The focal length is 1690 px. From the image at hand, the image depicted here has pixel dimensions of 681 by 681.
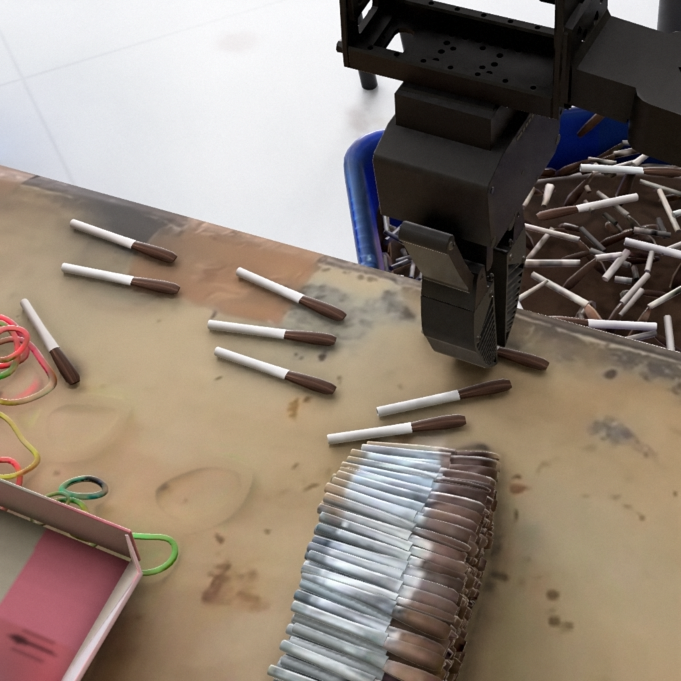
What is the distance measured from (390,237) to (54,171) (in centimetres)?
126.9

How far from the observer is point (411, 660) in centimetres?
66.6

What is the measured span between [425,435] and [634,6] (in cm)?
173.4

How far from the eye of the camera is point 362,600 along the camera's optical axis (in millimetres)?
680

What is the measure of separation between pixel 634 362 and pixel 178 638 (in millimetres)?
259

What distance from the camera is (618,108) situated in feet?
2.182

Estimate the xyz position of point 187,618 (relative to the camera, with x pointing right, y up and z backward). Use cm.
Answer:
(-6.7, -12.2, -74.0)

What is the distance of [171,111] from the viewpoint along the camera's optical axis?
231.5 cm

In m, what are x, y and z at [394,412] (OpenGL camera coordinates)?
(0.026, -0.034, -0.807)

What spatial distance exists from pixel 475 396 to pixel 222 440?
123mm

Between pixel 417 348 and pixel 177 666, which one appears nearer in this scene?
pixel 177 666

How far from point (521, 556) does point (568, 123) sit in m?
0.418

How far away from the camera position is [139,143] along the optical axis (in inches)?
89.43

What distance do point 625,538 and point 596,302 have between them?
11.70 inches

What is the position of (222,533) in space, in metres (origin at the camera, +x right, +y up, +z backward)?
(-0.054, -0.088, -0.770)

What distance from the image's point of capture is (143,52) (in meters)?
2.417

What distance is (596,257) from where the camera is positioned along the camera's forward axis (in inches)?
39.85

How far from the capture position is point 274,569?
754 mm

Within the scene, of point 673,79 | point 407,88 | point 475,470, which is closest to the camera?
point 673,79

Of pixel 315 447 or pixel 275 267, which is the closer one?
pixel 315 447

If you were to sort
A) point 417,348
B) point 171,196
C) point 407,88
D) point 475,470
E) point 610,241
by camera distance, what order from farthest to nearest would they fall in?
1. point 171,196
2. point 610,241
3. point 417,348
4. point 475,470
5. point 407,88

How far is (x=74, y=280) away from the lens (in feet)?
2.904

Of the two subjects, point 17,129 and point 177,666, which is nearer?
point 177,666
